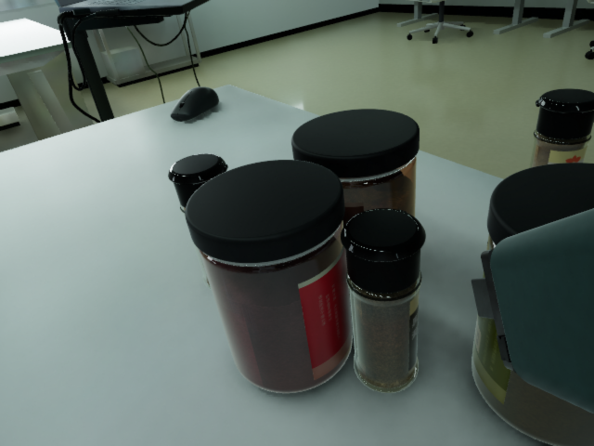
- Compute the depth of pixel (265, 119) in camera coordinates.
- 27.4 inches
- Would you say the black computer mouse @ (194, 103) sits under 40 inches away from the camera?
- yes
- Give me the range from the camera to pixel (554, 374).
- 3.9 inches
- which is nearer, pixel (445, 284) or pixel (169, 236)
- pixel (445, 284)
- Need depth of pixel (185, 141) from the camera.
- 25.9 inches
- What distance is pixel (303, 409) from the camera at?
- 10.1 inches
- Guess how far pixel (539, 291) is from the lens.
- 3.9 inches
